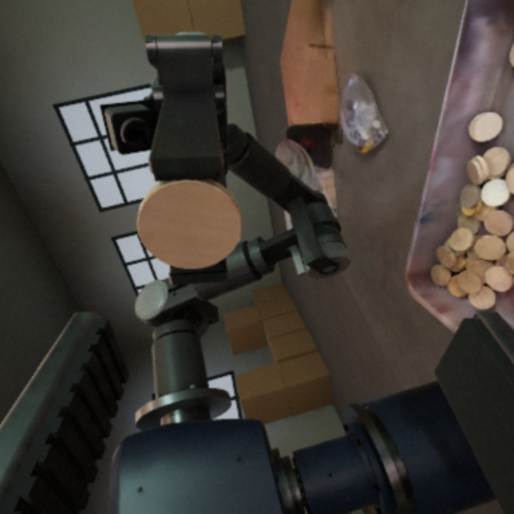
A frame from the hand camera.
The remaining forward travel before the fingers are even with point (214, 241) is 0.034 meters.
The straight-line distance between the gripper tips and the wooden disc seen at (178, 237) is 0.046 meters.
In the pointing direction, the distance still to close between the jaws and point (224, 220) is 0.035 meters.
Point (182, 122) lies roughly 0.077 meters from the fingertips.
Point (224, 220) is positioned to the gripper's left.
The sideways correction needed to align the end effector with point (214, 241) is 0.020 meters left.
